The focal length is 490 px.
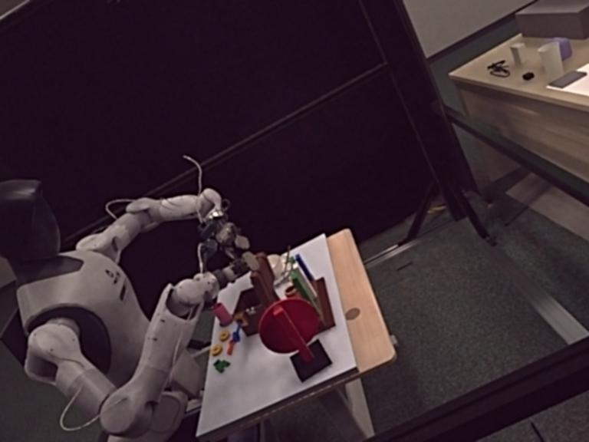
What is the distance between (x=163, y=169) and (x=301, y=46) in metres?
1.08

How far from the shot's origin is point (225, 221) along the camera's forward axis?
175.4cm

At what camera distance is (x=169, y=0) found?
256.0 cm

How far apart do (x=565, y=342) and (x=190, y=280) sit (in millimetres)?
1405

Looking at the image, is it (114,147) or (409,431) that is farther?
(114,147)

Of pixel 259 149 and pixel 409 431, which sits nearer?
pixel 409 431

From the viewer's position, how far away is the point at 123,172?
296.8 centimetres

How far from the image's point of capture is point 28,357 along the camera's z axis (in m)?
1.26

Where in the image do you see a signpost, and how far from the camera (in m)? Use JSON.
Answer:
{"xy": [307, 360], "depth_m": 1.368}

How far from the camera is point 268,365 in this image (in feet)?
4.88

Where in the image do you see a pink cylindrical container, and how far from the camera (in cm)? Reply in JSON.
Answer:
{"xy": [221, 315], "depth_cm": 177.5}

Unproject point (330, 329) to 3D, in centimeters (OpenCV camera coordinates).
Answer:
(10.7, 32.7, 148.6)

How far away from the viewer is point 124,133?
2.87 meters

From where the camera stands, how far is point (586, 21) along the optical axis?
215.1 cm

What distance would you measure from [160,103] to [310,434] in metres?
1.91

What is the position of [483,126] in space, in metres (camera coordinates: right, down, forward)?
(0.761, -0.378, 1.986)

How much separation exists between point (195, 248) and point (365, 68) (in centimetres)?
153.0

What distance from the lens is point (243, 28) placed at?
2.59m

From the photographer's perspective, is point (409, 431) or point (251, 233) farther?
point (251, 233)
